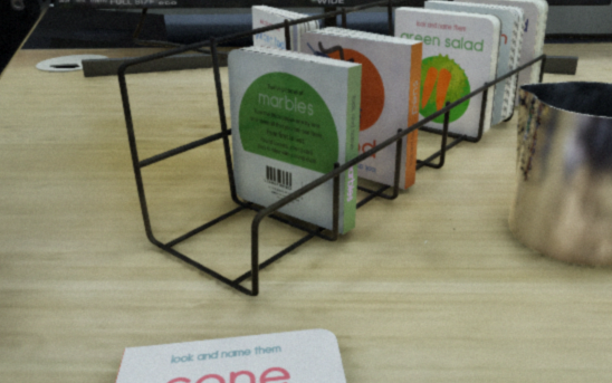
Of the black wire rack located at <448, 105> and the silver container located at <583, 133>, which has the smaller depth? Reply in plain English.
Pretty sure it's the silver container.
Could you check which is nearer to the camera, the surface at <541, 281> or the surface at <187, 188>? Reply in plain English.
The surface at <541, 281> sits closer.
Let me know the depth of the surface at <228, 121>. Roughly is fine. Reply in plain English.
The surface at <228, 121> sits about 54 cm away.
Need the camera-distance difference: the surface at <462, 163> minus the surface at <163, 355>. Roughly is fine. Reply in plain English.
Estimated 20 cm.
